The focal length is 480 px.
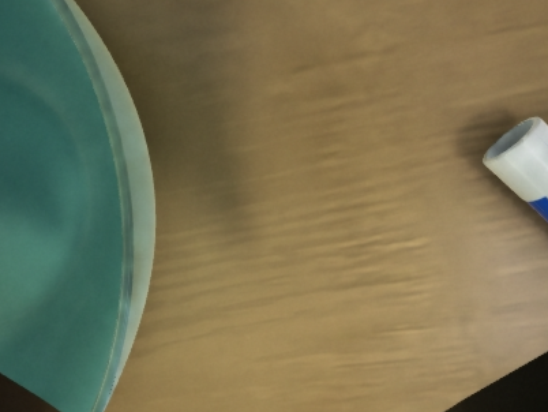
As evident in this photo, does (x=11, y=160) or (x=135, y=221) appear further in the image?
(x=11, y=160)

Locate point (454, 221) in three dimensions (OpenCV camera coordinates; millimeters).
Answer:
(54, 4, 149)

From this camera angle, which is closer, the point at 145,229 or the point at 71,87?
the point at 145,229

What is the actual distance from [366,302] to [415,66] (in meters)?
0.074

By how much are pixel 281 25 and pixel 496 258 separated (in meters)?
0.096

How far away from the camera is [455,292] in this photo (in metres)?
0.152

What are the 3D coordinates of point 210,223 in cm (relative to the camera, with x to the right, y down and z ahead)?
(-2.1, 0.5, 15.6)

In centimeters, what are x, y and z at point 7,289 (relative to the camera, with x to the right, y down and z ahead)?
(-9.2, 2.9, 16.1)

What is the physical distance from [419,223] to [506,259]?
2.7cm

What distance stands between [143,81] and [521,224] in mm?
125

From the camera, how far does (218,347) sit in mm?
161

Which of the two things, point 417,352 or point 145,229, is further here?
point 417,352

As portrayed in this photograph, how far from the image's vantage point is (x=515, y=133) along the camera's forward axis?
14.1cm

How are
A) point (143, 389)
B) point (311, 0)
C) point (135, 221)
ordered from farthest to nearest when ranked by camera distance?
point (143, 389) → point (311, 0) → point (135, 221)

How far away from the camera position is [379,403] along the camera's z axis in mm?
159

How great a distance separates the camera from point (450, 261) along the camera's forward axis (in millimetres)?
151

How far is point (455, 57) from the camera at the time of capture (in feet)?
0.470

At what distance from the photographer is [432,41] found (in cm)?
14.3

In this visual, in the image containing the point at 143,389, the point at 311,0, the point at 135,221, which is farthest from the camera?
the point at 143,389

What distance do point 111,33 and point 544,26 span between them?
13.2 cm

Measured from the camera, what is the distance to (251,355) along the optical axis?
160mm

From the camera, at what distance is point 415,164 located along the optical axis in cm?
14.8

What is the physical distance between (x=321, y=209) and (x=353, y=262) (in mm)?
20
